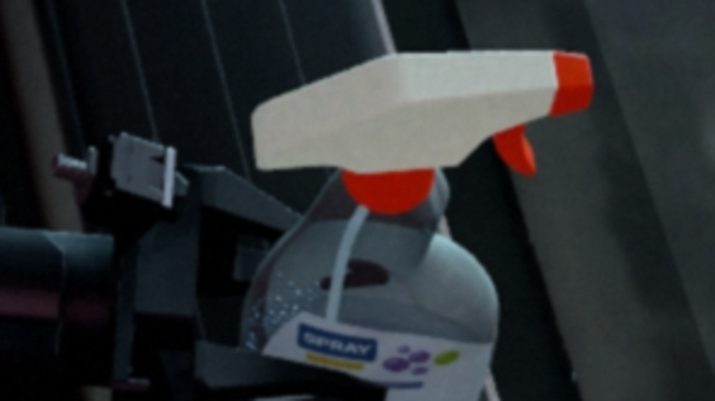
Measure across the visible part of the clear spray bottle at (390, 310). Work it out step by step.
Physical size ~ 9.5 cm
Opposite edges: (242, 310), (497, 310)
Size in pixels = 497 - 242 = 255 px
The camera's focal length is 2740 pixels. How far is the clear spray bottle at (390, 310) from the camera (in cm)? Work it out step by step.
Distance from the camera = focal length * physical size / size in pixels = 2740 * 9.5 / 255 = 102.1 cm
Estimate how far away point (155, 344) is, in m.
1.004
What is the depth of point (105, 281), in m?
1.004
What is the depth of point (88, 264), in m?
1.007
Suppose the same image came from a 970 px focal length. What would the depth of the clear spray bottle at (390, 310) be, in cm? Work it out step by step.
Distance from the camera = focal length * physical size / size in pixels = 970 * 9.5 / 255 = 36.1 cm
